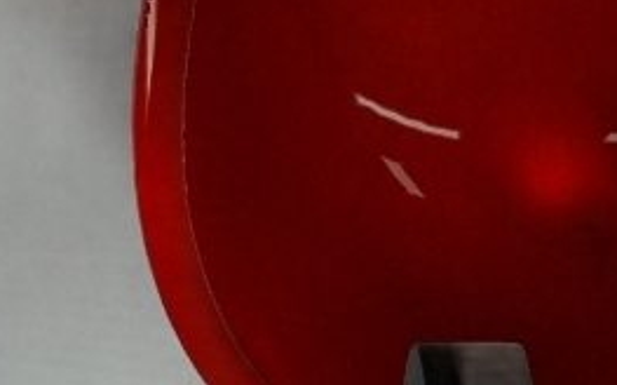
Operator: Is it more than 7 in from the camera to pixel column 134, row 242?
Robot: yes
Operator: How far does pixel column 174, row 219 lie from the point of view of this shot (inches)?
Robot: about 6.8 in
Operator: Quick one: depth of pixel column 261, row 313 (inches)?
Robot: about 8.1 in
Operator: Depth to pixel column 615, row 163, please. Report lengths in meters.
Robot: about 0.261 m
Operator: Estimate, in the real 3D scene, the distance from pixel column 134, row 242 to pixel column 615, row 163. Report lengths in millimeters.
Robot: about 69 mm
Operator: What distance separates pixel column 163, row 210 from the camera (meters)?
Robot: about 0.170 m
